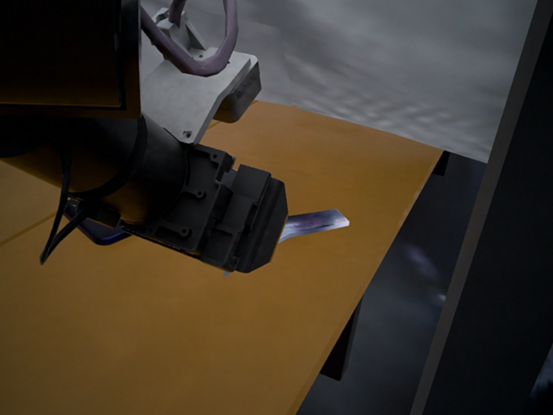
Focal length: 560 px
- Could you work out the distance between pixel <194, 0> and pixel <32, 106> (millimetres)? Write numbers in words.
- three hundred forty-nine millimetres
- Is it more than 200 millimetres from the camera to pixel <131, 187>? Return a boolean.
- true
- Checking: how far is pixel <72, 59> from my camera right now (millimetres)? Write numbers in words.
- one hundred sixty-six millimetres
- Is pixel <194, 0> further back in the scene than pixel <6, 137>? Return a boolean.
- true
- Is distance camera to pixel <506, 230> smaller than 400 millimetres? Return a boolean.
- true
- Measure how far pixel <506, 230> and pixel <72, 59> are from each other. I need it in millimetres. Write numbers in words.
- one hundred seventy-six millimetres
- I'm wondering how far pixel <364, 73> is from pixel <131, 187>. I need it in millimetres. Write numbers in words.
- three hundred thirty-six millimetres
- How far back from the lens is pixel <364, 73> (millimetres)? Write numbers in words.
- five hundred forty-eight millimetres
